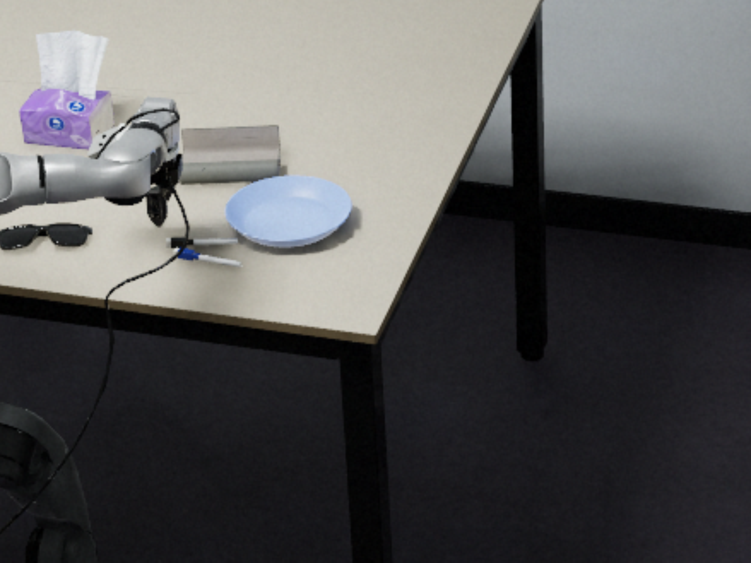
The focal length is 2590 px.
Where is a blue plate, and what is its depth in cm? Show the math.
Pixel: (269, 206)
Opposite edges: (226, 211), (350, 211)
Apparent size = 350 - 226 = 124 px
Physical size ~ 18.4 cm
Depth = focal length * physical size / apparent size = 2590 * 18.4 / 124 = 384.3 cm
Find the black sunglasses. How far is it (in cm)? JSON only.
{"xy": [7, 240], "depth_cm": 383.3}
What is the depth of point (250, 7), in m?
4.474
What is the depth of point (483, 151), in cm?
523.8
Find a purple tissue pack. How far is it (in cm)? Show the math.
Pixel: (65, 76)
Opposite edges: (63, 146), (75, 31)
Apparent size = sqrt((75 - 63)**2 + (146 - 31)**2) = 116 px
Physical size ~ 18.4 cm
Depth = focal length * physical size / apparent size = 2590 * 18.4 / 116 = 410.8 cm
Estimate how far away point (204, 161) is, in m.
3.961
